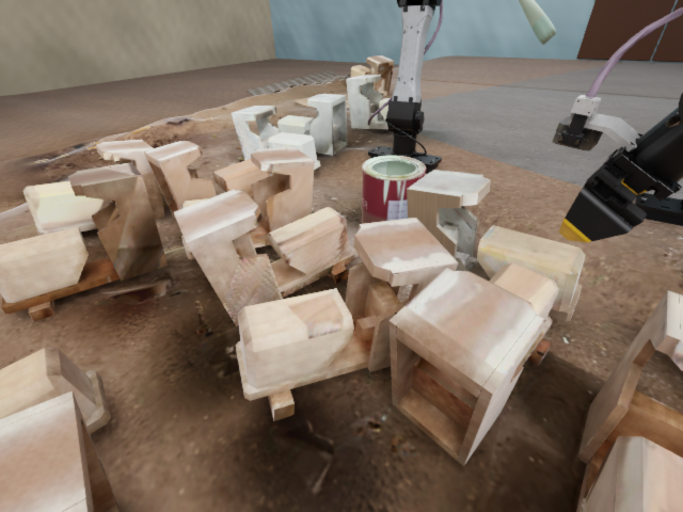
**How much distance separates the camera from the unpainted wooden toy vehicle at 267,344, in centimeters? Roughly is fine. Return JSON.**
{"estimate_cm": 36}

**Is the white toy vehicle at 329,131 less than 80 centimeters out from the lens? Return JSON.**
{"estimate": false}

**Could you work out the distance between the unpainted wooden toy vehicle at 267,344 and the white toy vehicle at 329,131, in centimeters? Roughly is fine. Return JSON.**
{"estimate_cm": 84}

